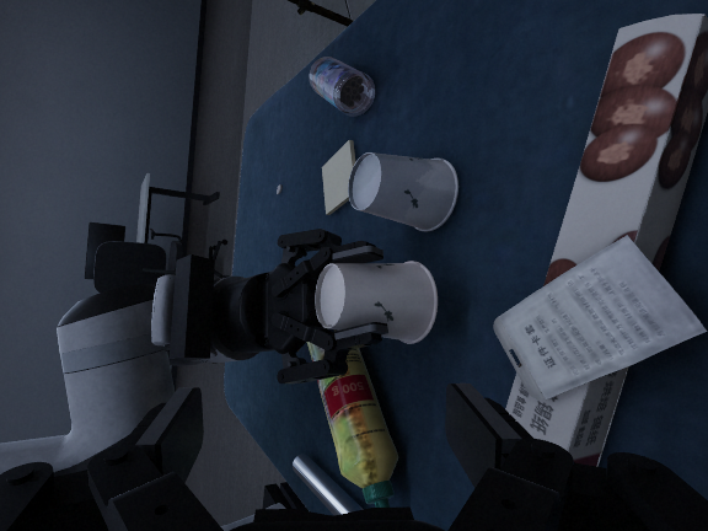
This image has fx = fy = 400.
[INFO] farther object (the long white box at (658, 137) | the yellow bottle at (354, 438)): yellow bottle
[INFO] more remote of the white paper cup at (387, 299) and the white card at (578, 330): white paper cup
[INFO] the black tripod at (300, 4) distance from viewpoint (centimeters): 115
[INFO] less depth (the spot at pixel (407, 169) vs the spot at pixel (601, 146)): spot at pixel (601, 146)
[INFO] the white card at (578, 330) to the long white box at (658, 137) straight line (centimeters): 11
[INFO] measured depth of the spot at pixel (311, 178) (centimeters): 65
[INFO] the spot at pixel (636, 352) z distance from camera (centimeters): 22
[INFO] distance from camera to the spot at pixel (80, 326) (centimeters): 34
